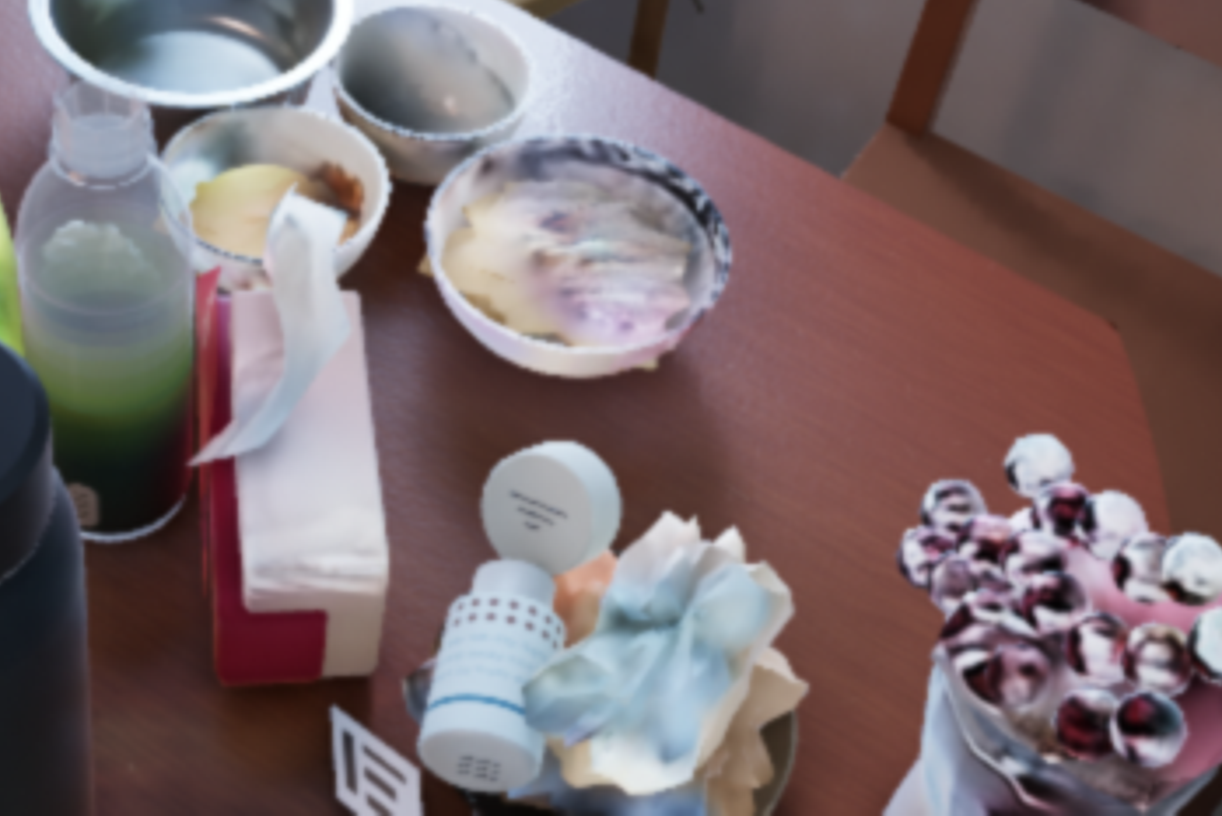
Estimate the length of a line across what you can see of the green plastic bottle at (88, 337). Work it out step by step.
Actual size ≈ 6.8 cm
Opposite edges: (21, 337), (191, 337)
Apparent size = 191 - 21 = 170 px
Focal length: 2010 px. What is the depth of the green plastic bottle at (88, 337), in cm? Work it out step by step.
Distance from the camera = focal length × actual size / apparent size = 2010 × 6.8 / 170 = 80.4 cm
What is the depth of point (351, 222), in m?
1.021
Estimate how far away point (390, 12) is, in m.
1.093
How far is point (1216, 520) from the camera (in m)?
1.420
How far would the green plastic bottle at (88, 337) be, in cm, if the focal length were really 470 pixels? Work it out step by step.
Distance from the camera = focal length × actual size / apparent size = 470 × 6.8 / 170 = 18.8 cm
